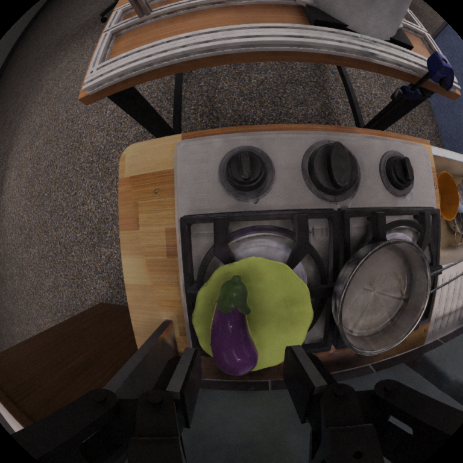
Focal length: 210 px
What planar move lines the claw up with the silver pan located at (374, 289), no forward motion?
a. 12 cm left, then 2 cm up
b. 12 cm right, then 2 cm up
Answer: b. 12 cm right, then 2 cm up
If the hand keeps moving straight where it points, how far until the fingertips are level with the purple eggplant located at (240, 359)?
a. 4 cm
b. 6 cm
c. 2 cm
Answer: a. 4 cm
What's the spacing between the jaw tips and the stove knob located at (333, 169)?
a. 10 cm
b. 15 cm
Answer: b. 15 cm
Distance from the end of the fingers to the surface at (168, 157), please.
a. 19 cm
b. 11 cm
Answer: a. 19 cm
